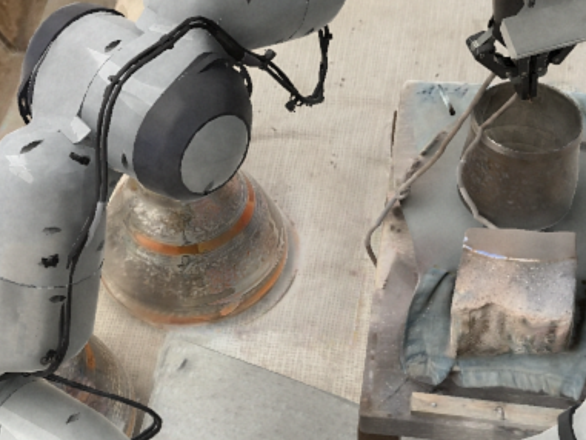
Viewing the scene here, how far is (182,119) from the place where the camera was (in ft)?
4.217

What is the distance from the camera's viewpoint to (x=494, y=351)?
179.7 centimetres

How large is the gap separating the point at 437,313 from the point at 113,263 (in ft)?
1.781

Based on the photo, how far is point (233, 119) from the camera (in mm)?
1309

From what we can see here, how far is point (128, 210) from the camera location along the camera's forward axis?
217.3 cm

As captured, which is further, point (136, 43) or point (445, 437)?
point (445, 437)

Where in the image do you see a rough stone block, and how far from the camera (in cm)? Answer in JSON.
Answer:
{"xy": [500, 311], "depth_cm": 173.9}

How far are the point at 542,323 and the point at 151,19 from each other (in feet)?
1.935

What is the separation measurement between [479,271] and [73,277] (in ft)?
1.822

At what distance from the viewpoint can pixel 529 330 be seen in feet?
5.740

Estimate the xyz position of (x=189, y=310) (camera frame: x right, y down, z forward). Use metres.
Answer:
(-0.132, 0.115, 2.178)

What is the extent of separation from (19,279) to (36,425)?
153mm

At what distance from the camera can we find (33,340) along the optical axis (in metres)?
1.362

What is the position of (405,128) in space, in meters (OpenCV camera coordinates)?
(0.133, -0.109, 2.045)

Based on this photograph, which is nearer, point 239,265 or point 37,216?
point 37,216

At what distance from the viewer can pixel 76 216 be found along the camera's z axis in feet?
4.329

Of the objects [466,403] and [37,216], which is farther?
[466,403]

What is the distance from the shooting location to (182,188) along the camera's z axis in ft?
4.298
